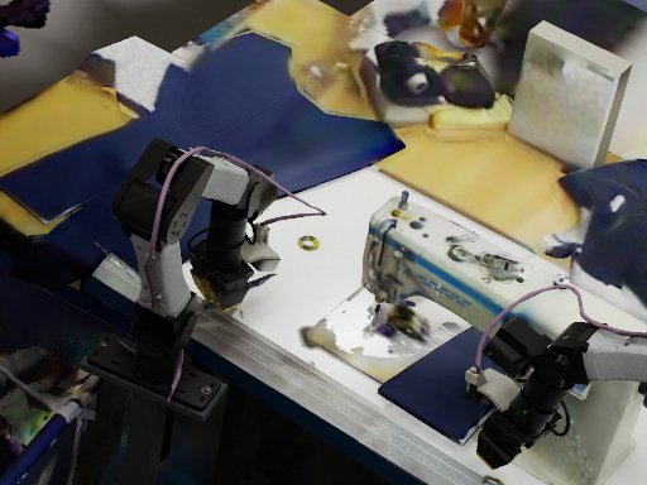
Let me know the depth of the white sewing machine at pixel (396, 273). I need it in feet. Tell me briefly.
Answer:
The camera is 9.1 ft from the white sewing machine at pixel (396, 273).
Tell me how far it is between the grey board at pixel (580, 114) and the white sewing machine at pixel (396, 273). I need it in feet. Tell me briefly.
Answer:
My estimate is 2.1 ft.
Report the depth value at the grey board at pixel (580, 114). I need it in feet. Tell me briefly.
Answer:
Maybe 10.7 ft.
Find the depth of the spot at (551, 173). I need it in feet. Tell me briefly.
Answer:
About 10.9 ft.
